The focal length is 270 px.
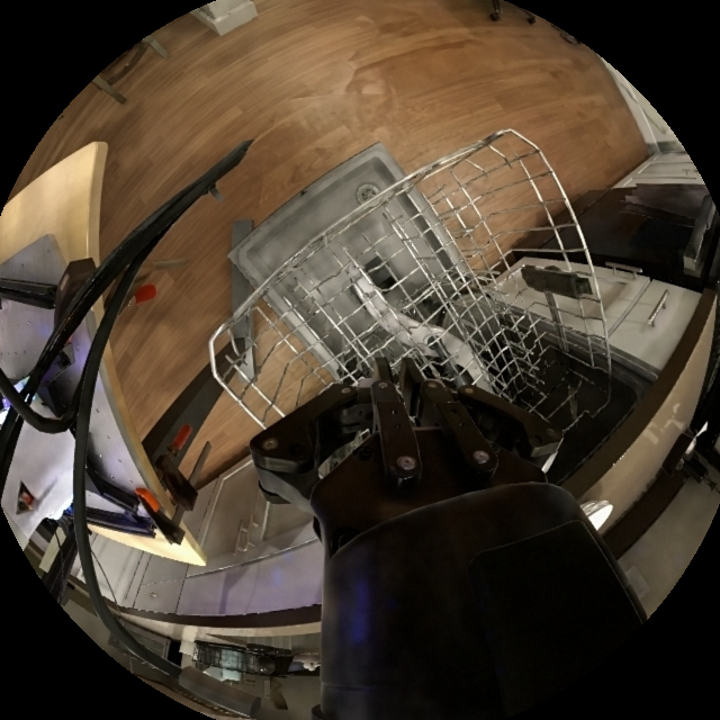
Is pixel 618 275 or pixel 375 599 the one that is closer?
pixel 375 599

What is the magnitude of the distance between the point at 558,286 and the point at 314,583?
0.737 meters

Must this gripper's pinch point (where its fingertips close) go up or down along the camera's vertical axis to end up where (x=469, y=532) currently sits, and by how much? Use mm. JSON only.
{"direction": "down", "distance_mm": 21}

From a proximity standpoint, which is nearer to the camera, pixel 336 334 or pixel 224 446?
pixel 336 334

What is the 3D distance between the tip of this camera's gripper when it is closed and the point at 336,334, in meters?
0.711

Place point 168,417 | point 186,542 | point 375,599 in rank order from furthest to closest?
1. point 168,417
2. point 186,542
3. point 375,599

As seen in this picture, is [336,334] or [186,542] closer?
[186,542]

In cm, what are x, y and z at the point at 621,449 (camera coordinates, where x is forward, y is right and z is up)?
(24.4, 38.8, -13.3)

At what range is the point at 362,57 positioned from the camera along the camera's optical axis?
0.604 metres

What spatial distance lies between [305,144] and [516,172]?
935 mm

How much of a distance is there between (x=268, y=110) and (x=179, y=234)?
61.7 cm

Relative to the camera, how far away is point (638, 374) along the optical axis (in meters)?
0.311

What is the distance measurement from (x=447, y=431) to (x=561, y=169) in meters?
1.636

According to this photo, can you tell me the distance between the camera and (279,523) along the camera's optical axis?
62.8cm

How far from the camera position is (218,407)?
1.129 meters

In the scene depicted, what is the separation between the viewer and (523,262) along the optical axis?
2.868ft

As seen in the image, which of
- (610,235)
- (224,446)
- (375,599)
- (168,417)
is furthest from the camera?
(224,446)

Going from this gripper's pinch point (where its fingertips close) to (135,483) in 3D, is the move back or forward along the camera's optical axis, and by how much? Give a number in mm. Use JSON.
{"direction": "forward", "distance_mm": 71}

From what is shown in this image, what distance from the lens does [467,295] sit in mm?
645

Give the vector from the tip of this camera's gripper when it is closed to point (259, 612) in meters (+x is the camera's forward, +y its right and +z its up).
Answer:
(0.211, -0.253, -0.573)

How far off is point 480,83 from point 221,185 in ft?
4.171

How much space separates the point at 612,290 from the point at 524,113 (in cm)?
108.8

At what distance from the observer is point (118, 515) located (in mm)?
270

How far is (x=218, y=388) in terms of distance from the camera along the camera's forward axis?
670 mm

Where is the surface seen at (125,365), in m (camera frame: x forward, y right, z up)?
(0.982, -1.183, -0.026)

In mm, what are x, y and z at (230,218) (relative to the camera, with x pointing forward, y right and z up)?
(840, -497, 540)

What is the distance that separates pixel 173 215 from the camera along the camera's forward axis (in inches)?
2.44
